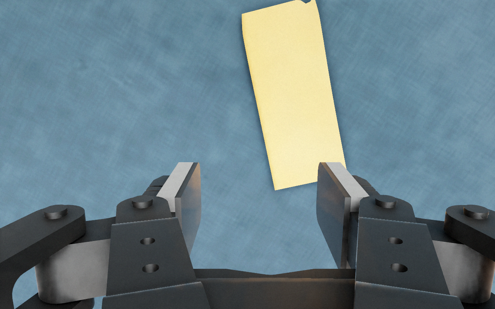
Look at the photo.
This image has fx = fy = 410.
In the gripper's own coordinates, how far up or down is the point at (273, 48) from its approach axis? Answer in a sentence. The up/down move of the end effector in its own frame that lines it up with the point at (273, 48) is 1.9 inches up.
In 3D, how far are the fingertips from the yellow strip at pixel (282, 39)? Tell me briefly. approx 4.7 inches
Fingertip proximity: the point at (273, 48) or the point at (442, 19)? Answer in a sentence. Pretty sure it's the point at (273, 48).
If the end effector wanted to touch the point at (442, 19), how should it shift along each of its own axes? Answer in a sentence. It's 4.1 inches to the right, 2.5 inches up and 4.2 inches forward.
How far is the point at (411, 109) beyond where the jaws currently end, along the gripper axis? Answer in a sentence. I'd say 4.1 inches.
